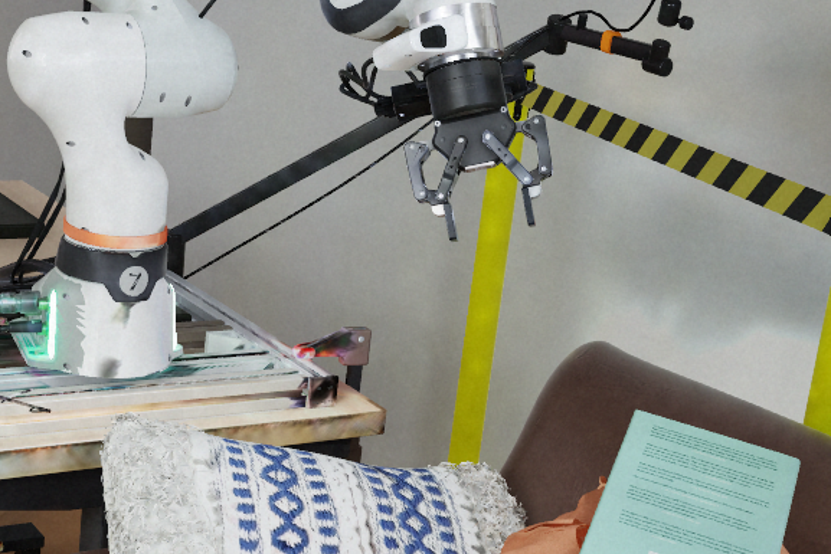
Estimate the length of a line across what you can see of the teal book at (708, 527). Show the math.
Actual size ≈ 15.8 cm
Edges: (602, 493), (780, 550)
Apparent size = √((780 − 602)² + (550 − 493)²) = 187 px
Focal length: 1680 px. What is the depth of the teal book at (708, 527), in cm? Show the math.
Distance = focal length × actual size / apparent size = 1680 × 15.8 / 187 = 141.9 cm
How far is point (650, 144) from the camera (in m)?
2.613
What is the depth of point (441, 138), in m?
1.657
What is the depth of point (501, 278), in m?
3.237
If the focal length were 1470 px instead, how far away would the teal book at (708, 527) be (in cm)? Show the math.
Distance = focal length × actual size / apparent size = 1470 × 15.8 / 187 = 124.2 cm
